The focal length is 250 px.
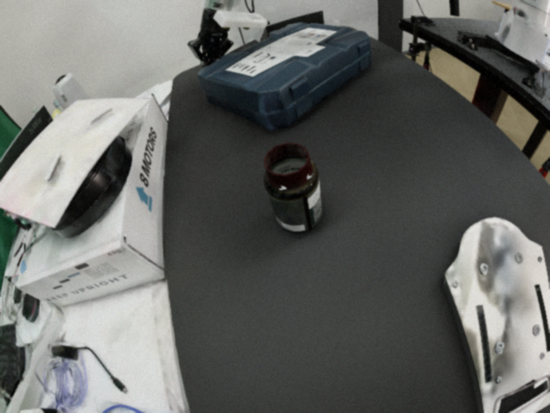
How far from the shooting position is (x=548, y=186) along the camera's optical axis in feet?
0.864

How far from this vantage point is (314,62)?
0.422 metres

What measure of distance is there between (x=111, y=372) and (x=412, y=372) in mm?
436

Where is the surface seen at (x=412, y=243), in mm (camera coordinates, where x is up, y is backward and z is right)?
(-48, -289, 179)

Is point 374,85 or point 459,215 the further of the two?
point 374,85

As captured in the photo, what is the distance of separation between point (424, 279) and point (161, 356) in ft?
1.221

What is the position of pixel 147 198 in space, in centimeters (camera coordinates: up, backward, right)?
(1.4, -39.3, -22.1)

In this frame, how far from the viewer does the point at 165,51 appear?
1.214 m

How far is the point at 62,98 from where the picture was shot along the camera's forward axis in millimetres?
517

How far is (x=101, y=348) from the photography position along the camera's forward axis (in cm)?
30.6

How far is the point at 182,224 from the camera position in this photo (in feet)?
1.247

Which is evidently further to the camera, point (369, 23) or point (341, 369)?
point (369, 23)

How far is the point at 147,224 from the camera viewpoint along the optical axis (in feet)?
1.198

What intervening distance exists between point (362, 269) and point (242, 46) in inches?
25.55

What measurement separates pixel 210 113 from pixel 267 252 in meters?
0.385

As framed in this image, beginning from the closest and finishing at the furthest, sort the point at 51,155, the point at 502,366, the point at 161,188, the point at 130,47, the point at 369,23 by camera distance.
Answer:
the point at 502,366, the point at 51,155, the point at 161,188, the point at 130,47, the point at 369,23

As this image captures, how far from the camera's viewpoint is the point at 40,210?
226 mm
